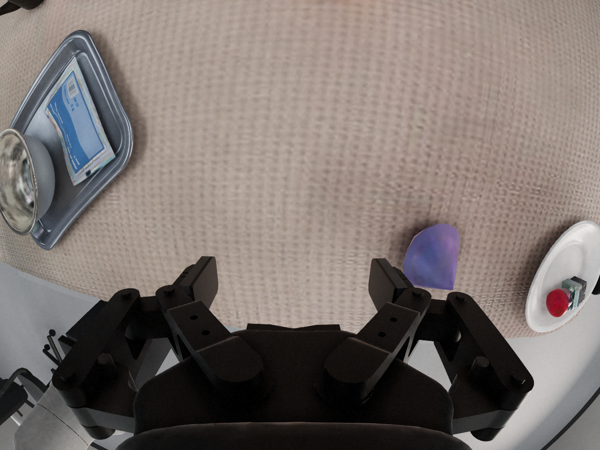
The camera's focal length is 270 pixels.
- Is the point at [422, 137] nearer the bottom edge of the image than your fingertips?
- No.
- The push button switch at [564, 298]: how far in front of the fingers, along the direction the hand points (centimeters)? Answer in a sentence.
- Ignoring sideways offset, the push button switch at [564, 298] is ahead of the fingertips along the gripper's pointing direction by 4.7 cm.
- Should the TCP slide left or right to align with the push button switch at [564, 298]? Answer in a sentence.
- The push button switch at [564, 298] is positioned to the gripper's right.
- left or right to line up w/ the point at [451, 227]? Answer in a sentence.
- The point at [451, 227] is positioned to the gripper's right.
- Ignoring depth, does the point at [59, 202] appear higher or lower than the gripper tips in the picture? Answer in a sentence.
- In the picture, the point at [59, 202] appears higher than the gripper tips.
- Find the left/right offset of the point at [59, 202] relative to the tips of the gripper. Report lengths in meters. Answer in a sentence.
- The off-center distance of the point at [59, 202] from the gripper centerline is 0.306 m left.
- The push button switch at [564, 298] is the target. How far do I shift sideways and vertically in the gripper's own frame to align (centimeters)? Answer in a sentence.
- The in-plane displacement from the gripper axis to the push button switch at [564, 298] amounts to 35.1 cm right and 8.9 cm down.
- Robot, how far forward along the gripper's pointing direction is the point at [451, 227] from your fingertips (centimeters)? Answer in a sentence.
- Along where the gripper points, the separation between its tips and the point at [451, 227] is 7.7 cm.
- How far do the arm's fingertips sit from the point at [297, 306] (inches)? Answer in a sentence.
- The distance separating the point at [297, 306] from the fingertips is 5.7 in.
